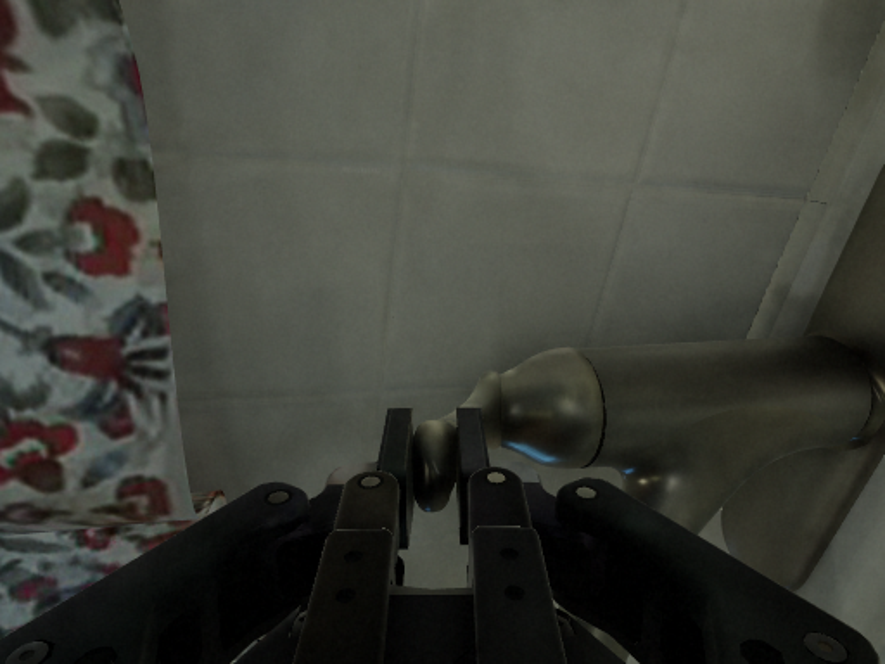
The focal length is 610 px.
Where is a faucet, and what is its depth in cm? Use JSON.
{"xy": [714, 443], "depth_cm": 25.2}
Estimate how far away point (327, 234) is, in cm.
25.3
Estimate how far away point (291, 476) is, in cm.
31.2
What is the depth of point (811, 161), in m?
0.304
